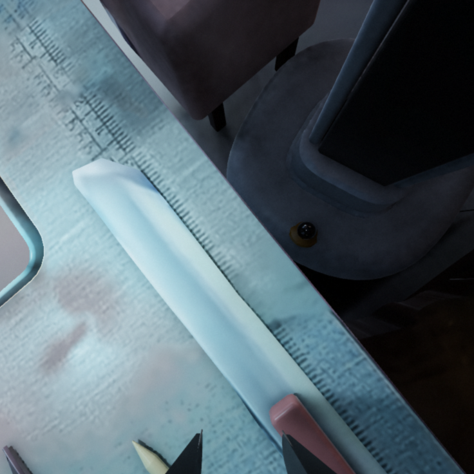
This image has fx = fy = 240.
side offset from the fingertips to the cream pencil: left: 0.04 metres
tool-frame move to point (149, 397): left: 0.05 metres, down: 0.02 metres, forward: 0.07 metres
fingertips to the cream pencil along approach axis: 0.06 metres
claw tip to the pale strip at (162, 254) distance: 0.09 metres
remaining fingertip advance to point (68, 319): 0.07 metres
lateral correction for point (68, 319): left: 0.10 metres
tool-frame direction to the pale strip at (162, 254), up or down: up
